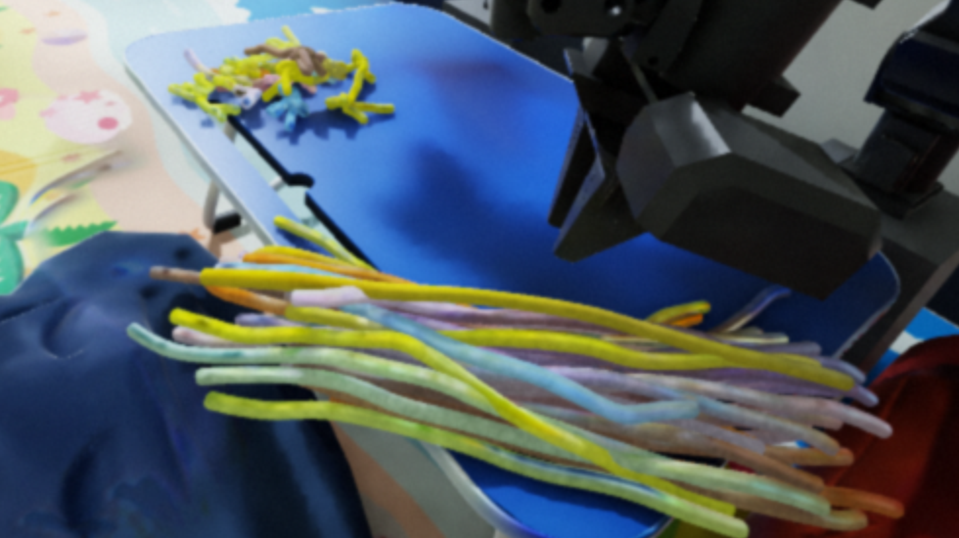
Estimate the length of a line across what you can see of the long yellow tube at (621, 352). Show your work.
True size: about 13.8 cm
Edge pixels: (453, 330), (728, 367)
Size in pixels = sqrt((728 - 453)^2 + (367 - 330)^2) = 277 px
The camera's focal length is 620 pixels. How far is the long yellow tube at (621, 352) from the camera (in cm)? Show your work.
Distance from the camera = focal length * true size / size in pixels = 620 * 13.8 / 277 = 30.9 cm
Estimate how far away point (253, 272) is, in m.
0.295
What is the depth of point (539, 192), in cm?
48.1
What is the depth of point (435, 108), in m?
0.579
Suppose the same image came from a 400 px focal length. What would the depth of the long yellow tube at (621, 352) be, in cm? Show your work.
Distance from the camera = focal length * true size / size in pixels = 400 * 13.8 / 277 = 19.9 cm
